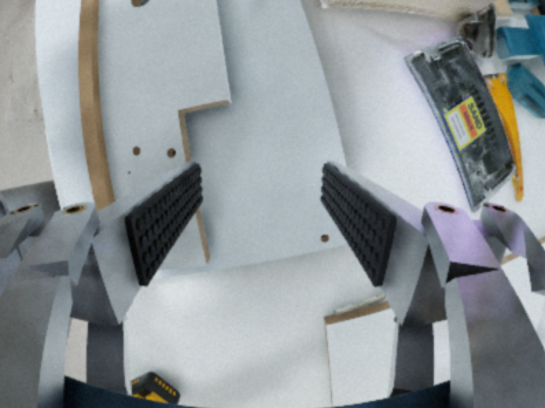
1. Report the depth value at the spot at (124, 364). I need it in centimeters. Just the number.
3.9
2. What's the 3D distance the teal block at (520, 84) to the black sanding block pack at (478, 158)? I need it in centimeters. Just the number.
11.6
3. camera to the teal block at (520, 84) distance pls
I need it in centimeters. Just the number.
18.2
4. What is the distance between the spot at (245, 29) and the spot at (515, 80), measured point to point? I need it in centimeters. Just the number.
28.9
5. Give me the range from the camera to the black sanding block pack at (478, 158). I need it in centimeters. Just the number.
20.9
